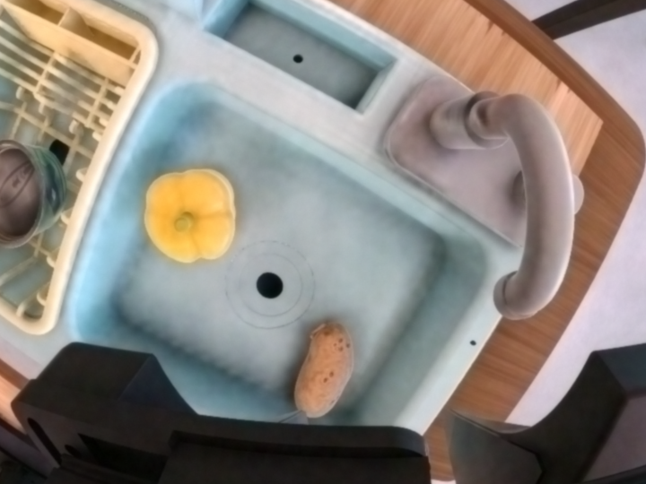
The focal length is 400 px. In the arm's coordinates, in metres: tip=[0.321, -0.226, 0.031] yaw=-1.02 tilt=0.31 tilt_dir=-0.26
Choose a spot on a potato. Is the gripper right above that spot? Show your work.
Potato: at (333, 341)
Where the gripper would land: (336, 312)
Error right in the image ≈ -0.006 m
Error up in the image ≈ -0.007 m
Image right, in the arm's axes = (cos(yaw), sin(yaw)) = (cos(-1.02), sin(-1.02)) = (0.523, -0.852)
Image up, in the arm's axes = (-sin(yaw), cos(yaw)) = (0.852, 0.523)
Move = error right × image right + error up × image up = -0.006 × (0.523, -0.852) + (-0.007) × (0.852, 0.523) = (-0.009, 0.001) m
Goal = tip + move = (0.321, -0.226) + (-0.009, 0.001) = (0.312, -0.225) m
Length of the move = √((-0.009)² + 0.001²) = 0.009 m
Lined up (within 0.02 m)? 0.009 < 0.02, so yes
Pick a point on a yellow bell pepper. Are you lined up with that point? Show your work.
Yellow bell pepper: at (207, 213)
Where the gripper would land: (336, 312)
Error right in the image ≈ -0.069 m
Error up in the image ≈ 0.079 m
Image right, in the arm's axes = (cos(yaw), sin(yaw)) = (cos(-1.02), sin(-1.02)) = (0.523, -0.852)
Image up, in the arm's axes = (-sin(yaw), cos(yaw)) = (0.852, 0.523)
Move = error right × image right + error up × image up = -0.069 × (0.523, -0.852) + 0.079 × (0.852, 0.523) = (0.031, 0.100) m
Goal = tip + move = (0.321, -0.226) + (0.031, 0.100) = (0.352, -0.126) m
Length of the move = √(0.031² + 0.100²) = 0.105 m
Lined up (within 0.02 m)? 0.105 ≥ 0.02, so no
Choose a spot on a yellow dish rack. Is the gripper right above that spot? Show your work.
Yellow dish rack: at (75, 26)
Where the gripper would land: (336, 312)
Error right in the image ≈ -0.152 m
Error up in the image ≈ 0.188 m
Image right, in the arm's axes = (cos(yaw), sin(yaw)) = (cos(-1.02), sin(-1.02)) = (0.523, -0.852)
Image up, in the arm's axes = (-sin(yaw), cos(yaw)) = (0.852, 0.523)
Move = error right × image right + error up × image up = -0.152 × (0.523, -0.852) + 0.188 × (0.852, 0.523) = (0.081, 0.228) m
Goal = tip + move = (0.321, -0.226) + (0.081, 0.228) = (0.402, 0.002) m
Length of the move = √(0.081² + 0.228²) = 0.242 m
Lined up (within 0.02 m)? 0.242 ≥ 0.02, so no
